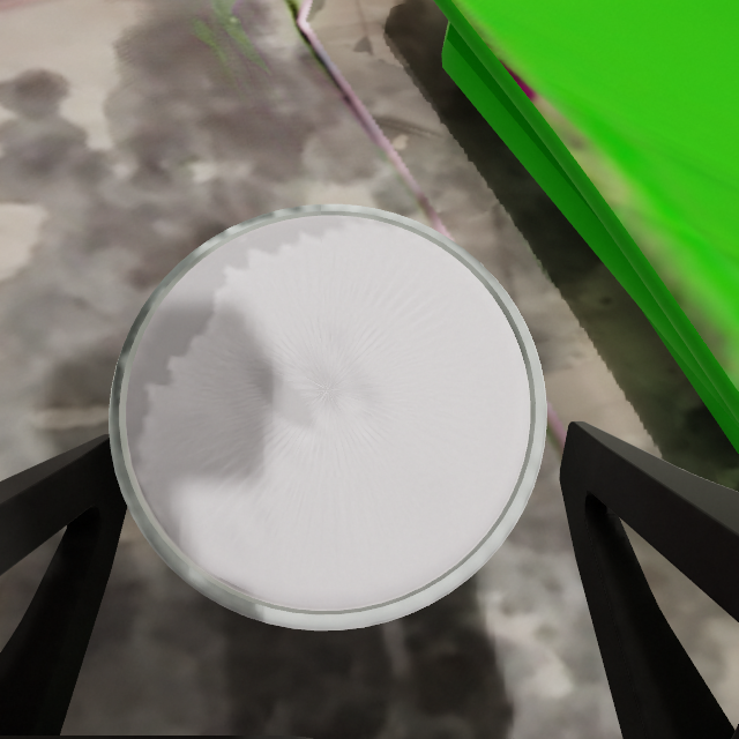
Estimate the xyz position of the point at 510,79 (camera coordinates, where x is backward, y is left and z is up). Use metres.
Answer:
(-0.181, -0.040, 0.082)

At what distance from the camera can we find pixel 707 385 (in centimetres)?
18.0

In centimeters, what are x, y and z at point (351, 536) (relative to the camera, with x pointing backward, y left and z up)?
(-10.5, 0.3, -2.7)

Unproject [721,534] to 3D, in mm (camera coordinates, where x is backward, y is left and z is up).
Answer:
(-73, -40, -19)

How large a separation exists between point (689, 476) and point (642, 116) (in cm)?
12.6

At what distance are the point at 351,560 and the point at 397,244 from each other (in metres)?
0.06

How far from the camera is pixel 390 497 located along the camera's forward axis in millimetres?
107

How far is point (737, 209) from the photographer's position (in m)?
0.17

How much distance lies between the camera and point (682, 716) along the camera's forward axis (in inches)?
3.71

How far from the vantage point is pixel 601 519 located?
0.372ft

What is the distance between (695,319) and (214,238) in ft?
0.39

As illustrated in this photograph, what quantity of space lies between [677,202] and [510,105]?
0.192ft

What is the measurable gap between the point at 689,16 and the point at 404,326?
149mm

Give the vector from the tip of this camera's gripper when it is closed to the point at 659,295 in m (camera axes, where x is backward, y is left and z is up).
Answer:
(-0.037, -0.080, 0.036)

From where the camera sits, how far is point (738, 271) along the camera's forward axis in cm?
16.3

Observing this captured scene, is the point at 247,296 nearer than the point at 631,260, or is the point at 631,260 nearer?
the point at 247,296

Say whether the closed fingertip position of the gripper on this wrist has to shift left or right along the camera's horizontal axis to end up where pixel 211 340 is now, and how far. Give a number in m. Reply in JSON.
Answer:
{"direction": "left", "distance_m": 0.023}

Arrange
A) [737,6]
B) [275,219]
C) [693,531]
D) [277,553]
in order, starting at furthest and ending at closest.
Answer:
[737,6] > [275,219] > [277,553] > [693,531]

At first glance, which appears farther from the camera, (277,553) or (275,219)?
(275,219)

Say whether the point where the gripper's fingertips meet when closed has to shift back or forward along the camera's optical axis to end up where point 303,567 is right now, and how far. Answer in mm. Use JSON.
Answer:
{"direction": "back", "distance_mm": 23}

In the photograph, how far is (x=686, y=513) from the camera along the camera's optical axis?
3.16 inches

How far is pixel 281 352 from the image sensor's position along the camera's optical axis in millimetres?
114

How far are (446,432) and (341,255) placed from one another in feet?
0.13

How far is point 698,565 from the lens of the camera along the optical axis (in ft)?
0.26

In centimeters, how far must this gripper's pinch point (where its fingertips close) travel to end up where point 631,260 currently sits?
9.7

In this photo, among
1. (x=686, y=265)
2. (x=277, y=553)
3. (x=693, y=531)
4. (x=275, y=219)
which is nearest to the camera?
(x=693, y=531)

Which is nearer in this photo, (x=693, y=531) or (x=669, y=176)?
(x=693, y=531)
